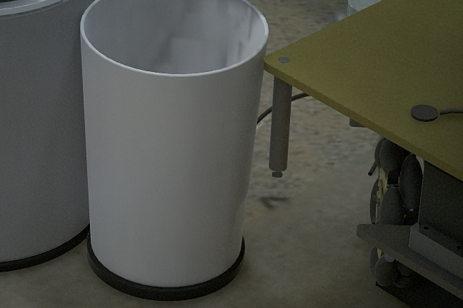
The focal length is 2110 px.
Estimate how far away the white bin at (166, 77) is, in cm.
227.4
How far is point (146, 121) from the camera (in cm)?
219.0
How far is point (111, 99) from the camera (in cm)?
219.8
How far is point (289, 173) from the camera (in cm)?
254.6
